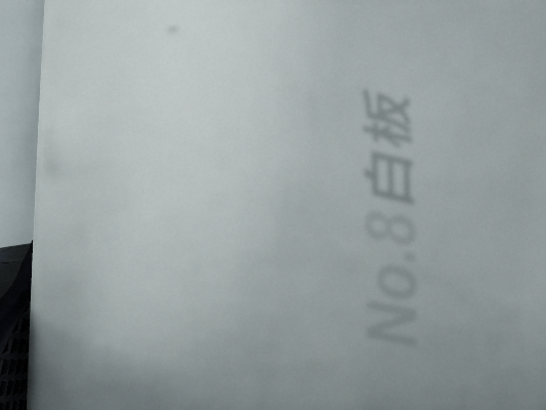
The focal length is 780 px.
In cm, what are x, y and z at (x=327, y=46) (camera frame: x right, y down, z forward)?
(0.5, -1.4, 6.8)

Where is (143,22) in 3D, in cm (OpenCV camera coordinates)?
(-1.1, -1.6, 6.9)

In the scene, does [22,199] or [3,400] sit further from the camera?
[22,199]

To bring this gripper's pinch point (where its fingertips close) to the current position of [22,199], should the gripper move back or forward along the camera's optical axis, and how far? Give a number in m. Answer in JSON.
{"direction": "forward", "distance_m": 0.031}

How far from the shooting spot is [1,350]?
6.2cm

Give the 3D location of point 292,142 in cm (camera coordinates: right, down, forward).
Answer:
(0.2, -0.5, 6.7)

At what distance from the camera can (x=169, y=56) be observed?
0.223 ft

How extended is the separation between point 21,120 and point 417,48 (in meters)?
0.065

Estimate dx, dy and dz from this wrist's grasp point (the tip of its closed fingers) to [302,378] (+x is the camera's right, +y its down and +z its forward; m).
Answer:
(-0.007, 0.003, -0.018)

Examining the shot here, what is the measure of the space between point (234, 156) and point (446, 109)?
19mm

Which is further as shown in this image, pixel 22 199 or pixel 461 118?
pixel 22 199

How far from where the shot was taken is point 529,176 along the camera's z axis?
0.068 meters

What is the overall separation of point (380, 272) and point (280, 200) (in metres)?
0.010

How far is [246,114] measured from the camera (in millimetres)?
67

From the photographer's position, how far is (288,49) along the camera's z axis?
0.068m

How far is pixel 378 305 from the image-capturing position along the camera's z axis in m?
0.065

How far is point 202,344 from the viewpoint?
0.211 ft

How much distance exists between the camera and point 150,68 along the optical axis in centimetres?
6.8

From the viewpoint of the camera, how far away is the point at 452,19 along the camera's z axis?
0.070m

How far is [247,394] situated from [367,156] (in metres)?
0.022

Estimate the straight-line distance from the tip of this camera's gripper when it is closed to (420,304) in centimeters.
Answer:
1.8
